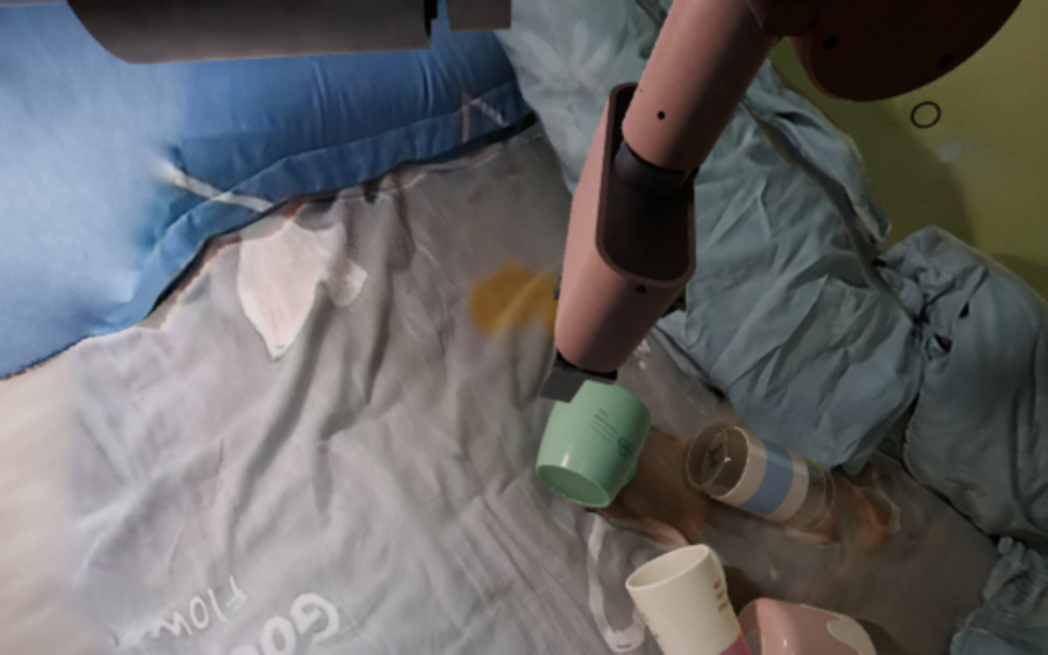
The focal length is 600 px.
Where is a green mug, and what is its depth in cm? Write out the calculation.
Location: (591, 460)
Opposite edges: (546, 427), (636, 457)
Size in the image = √((636 - 546)² + (457 - 427)²) = 95 px
Actual size ≈ 8.5 cm
Depth = focal length × actual size / size in the image = 600 × 8.5 / 95 = 53.7 cm
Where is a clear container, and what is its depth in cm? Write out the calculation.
Location: (736, 457)
Opposite edges: (747, 510), (774, 444)
Size in the image = √((774 - 747)² + (510 - 444)²) = 71 px
Actual size ≈ 7.2 cm
Depth = focal length × actual size / size in the image = 600 × 7.2 / 71 = 60.8 cm
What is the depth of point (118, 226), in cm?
44.5
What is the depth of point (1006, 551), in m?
0.76
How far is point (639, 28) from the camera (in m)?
0.65
